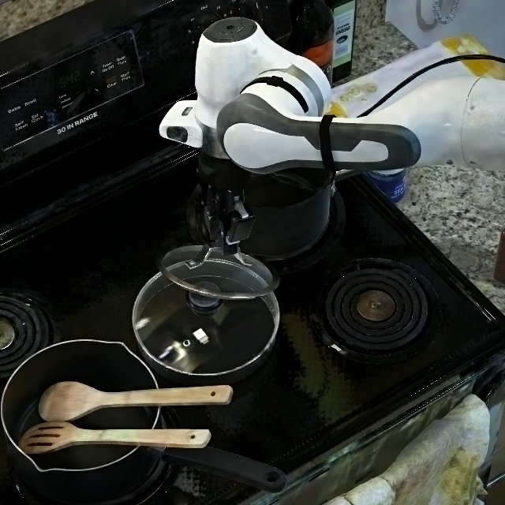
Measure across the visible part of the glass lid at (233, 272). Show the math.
Real span ≈ 17.7 cm
Endpoints: (156, 255), (279, 283)
Span in pixels = √((279 - 156)² + (283 - 255)²) = 126 px
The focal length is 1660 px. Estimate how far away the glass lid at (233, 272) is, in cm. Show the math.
Depth = focal length × real span / span in pixels = 1660 × 17.7 / 126 = 233.2 cm
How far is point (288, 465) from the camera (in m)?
2.193
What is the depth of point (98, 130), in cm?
241.2
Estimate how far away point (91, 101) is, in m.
2.359
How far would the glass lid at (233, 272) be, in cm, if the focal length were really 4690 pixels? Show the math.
Depth = focal length × real span / span in pixels = 4690 × 17.7 / 126 = 658.8 cm
